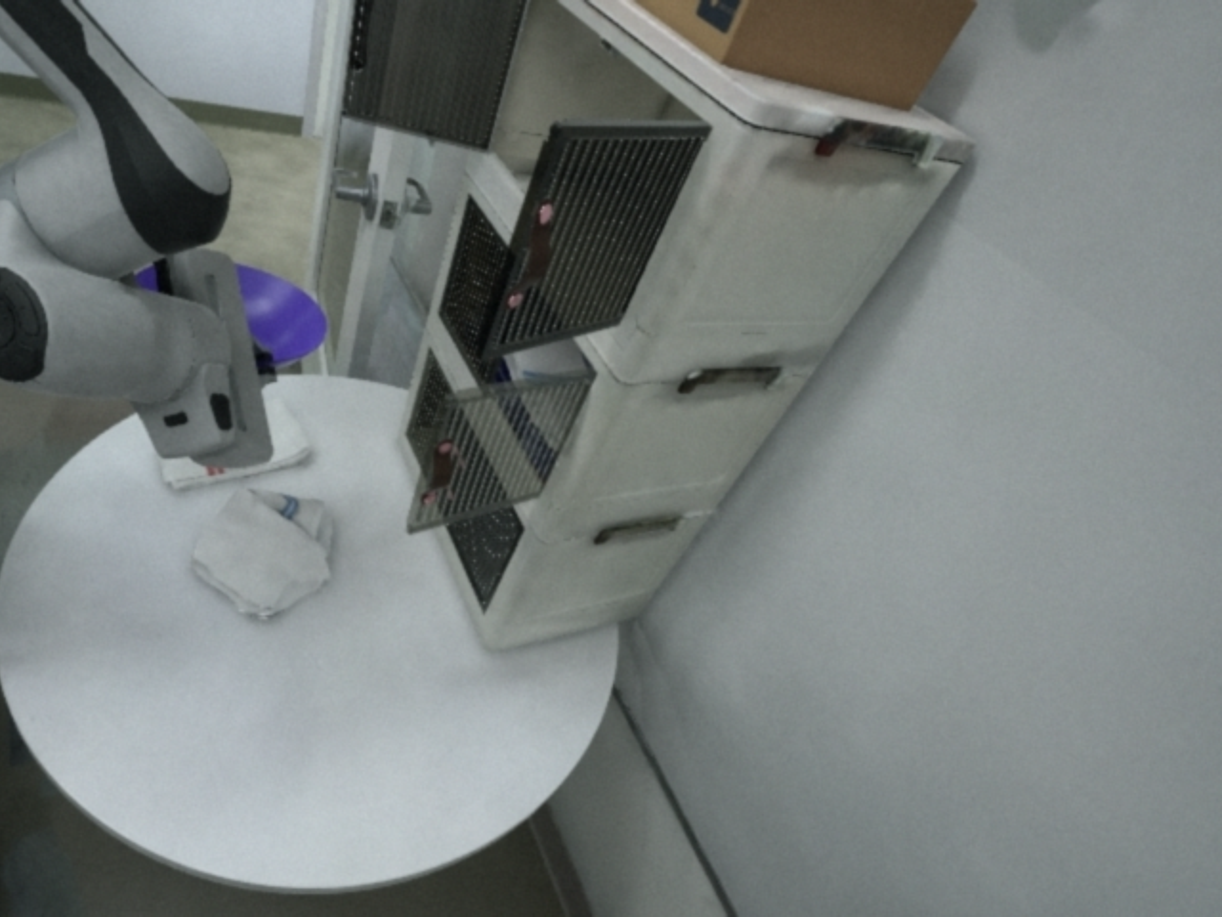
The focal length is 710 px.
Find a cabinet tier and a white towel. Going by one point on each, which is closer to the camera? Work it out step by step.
Cabinet tier: pixel (661, 465), depth ≈ 89.1 cm
White towel: pixel (279, 568), depth ≈ 105.9 cm
Depths: 89.1 < 105.9
Answer: cabinet tier
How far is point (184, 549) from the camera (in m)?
1.054
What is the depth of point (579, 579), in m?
1.034
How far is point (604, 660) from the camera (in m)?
1.140
